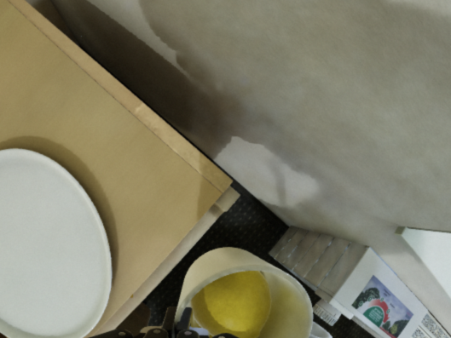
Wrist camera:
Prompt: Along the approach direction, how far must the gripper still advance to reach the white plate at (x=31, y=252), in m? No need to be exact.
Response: 0.11

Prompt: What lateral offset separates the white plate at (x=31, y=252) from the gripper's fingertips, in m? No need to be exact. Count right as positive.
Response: -0.20

